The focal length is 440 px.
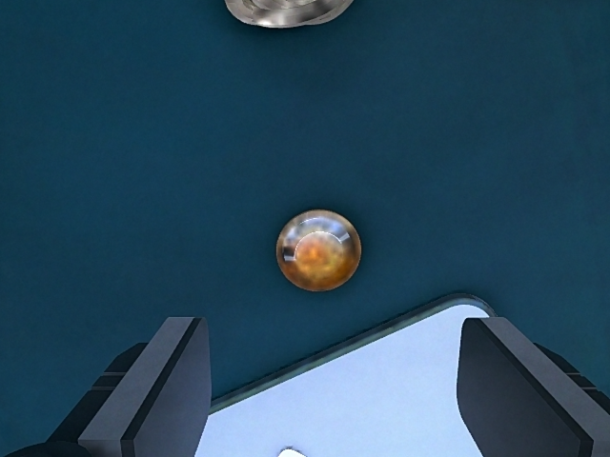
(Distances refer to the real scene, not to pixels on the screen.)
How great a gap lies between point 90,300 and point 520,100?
17.0 cm

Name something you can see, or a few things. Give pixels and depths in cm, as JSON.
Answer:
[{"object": "glossy amber-brown disc", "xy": [315, 263], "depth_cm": 15.2}]

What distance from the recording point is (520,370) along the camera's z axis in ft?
0.216

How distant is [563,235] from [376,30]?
10.0cm

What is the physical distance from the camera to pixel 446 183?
155mm

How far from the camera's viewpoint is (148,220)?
0.157 meters

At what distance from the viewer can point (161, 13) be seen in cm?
14.2

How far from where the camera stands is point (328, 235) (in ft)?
0.490

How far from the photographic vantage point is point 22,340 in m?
0.167

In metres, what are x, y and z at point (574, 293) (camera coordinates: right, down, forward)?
(0.102, 0.025, 0.165)

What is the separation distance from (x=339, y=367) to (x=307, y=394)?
17 mm

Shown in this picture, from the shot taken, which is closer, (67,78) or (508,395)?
(508,395)

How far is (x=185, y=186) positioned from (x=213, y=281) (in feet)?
0.120

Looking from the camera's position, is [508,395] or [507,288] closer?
[508,395]

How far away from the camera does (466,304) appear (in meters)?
0.159

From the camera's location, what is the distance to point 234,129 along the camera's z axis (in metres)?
0.150

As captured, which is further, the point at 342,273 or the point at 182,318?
the point at 342,273

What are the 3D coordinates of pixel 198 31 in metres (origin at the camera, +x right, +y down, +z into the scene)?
(-0.035, -0.064, 0.143)
